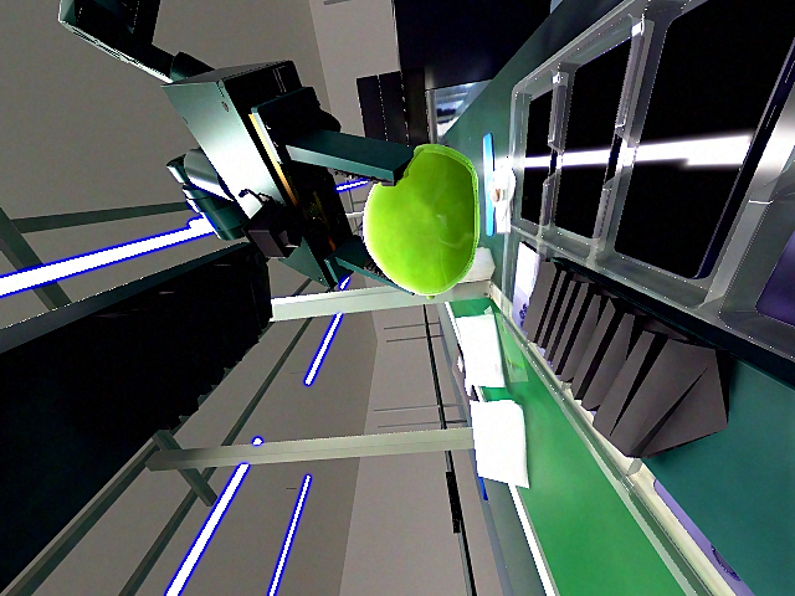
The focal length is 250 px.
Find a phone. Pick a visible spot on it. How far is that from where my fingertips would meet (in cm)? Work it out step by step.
Where the fingertips would meet: pixel (401, 289), depth ≈ 7.8 cm
Phone: pixel (695, 201), depth ≈ 17.2 cm
Ahead = object depth - fingertip depth = 17.2 - 7.8 = 9.4 cm
Right of the fingertips ≈ 20.0 cm
Down from the fingertips ≈ -6.3 cm
Distance = √(ahead² + right² + down²) = √(9.4² + 20.0² + (-6.3)²) = 23.0 cm
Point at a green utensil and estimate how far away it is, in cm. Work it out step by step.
Location: (439, 226)
Opposite edges: (421, 145), (421, 294)
Apparent span = 294 - 145 = 149 px
Real span ≈ 7.0 cm
Distance from the camera = focal length × real span / apparent span = 250 × 7.0 / 149 = 11.7 cm
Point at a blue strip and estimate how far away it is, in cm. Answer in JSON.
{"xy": [488, 152], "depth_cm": 58.0}
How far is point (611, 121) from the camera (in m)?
0.231
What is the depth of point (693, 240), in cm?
17.5
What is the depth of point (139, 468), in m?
0.931
